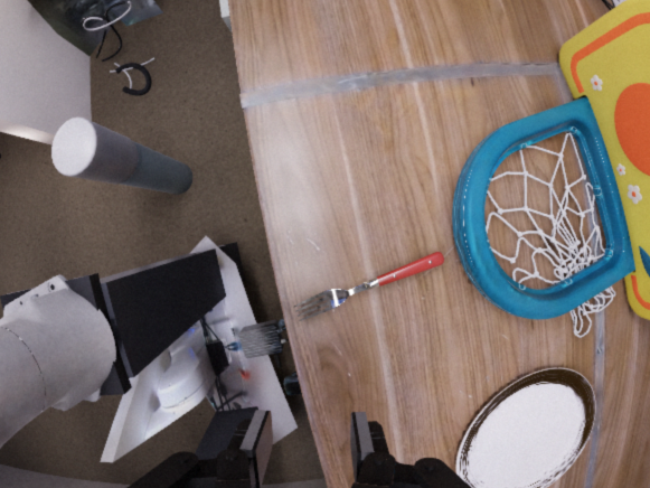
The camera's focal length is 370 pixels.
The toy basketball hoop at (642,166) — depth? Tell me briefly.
Around 34.7 centimetres.
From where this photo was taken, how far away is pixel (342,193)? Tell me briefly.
Looks like 44.3 centimetres.
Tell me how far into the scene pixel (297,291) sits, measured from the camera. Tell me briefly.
It's about 45.0 centimetres away.
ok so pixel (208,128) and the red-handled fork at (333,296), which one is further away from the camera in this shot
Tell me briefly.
The farther one is pixel (208,128).
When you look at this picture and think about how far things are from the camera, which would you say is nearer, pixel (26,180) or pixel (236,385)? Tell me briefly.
The closer one is pixel (236,385).
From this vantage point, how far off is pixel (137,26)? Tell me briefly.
Approximately 124.1 centimetres.
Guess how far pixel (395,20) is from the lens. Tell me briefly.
42.8 centimetres or so.
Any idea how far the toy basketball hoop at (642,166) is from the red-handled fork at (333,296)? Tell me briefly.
Around 44.2 centimetres, point to point.
